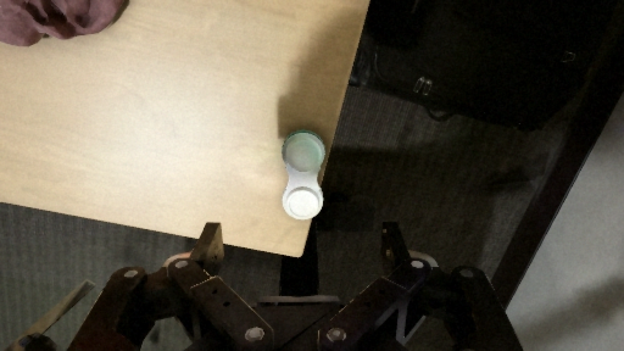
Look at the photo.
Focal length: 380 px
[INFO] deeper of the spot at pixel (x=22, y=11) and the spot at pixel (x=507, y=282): spot at pixel (x=507, y=282)
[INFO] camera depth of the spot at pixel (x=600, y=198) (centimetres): 94.1
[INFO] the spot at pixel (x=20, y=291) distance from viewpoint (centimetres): 126.5
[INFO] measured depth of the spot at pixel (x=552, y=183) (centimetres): 110.3
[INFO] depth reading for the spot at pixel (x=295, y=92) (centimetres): 26.7
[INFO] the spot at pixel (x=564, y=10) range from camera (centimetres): 73.7
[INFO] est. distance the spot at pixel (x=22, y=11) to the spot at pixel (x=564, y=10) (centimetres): 86.3
